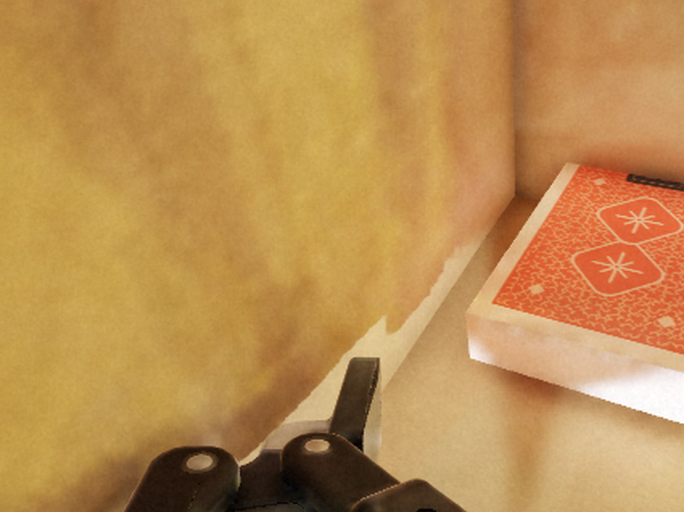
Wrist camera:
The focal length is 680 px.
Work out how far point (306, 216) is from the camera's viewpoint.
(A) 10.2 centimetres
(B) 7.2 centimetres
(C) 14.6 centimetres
C
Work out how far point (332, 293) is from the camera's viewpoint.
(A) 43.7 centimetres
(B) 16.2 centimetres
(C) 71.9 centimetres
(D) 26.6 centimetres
B
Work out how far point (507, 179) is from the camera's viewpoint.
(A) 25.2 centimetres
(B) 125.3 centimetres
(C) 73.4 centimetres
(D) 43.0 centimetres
A
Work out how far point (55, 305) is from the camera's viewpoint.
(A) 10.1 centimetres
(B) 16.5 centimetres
A
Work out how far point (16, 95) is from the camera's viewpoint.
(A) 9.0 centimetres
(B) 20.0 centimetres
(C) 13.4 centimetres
A
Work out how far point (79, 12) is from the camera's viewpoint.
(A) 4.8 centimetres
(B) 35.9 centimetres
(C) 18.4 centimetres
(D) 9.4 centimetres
D
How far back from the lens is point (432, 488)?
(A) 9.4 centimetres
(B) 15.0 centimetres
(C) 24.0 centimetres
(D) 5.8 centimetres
A
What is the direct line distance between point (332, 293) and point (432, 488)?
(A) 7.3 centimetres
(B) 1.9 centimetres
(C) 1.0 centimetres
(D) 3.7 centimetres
A
